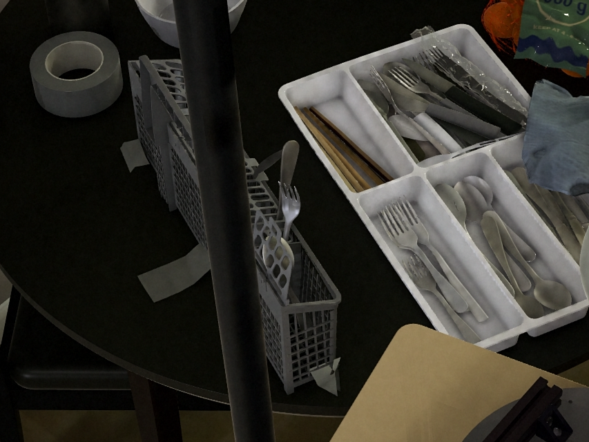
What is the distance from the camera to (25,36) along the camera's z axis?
230.9 cm

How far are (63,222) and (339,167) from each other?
1.174 feet

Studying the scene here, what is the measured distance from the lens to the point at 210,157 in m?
0.974

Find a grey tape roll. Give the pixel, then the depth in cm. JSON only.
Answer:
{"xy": [105, 63], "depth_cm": 218.7}

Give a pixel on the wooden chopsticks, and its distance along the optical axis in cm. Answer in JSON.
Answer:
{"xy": [329, 121], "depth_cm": 215.0}

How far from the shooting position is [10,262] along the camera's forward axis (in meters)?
2.019

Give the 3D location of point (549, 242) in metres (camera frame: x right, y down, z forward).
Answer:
(0.305, 0.025, 1.954)

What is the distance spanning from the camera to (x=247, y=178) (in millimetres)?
1976

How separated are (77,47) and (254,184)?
17.29 inches

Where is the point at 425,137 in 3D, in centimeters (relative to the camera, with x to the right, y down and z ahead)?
(16.9, -10.8, 210.6)

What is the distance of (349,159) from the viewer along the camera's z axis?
2109 mm

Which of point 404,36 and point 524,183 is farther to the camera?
point 404,36

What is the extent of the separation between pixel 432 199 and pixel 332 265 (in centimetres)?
14.9

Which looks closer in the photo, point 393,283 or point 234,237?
point 234,237

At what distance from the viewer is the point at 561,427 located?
4.871 ft

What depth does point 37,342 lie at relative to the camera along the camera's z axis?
2275mm

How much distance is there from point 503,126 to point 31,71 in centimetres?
63.2

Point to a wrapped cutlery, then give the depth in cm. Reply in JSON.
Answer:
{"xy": [481, 87], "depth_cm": 213.7}

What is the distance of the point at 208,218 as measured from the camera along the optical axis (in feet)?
3.343

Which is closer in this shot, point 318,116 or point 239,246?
point 239,246
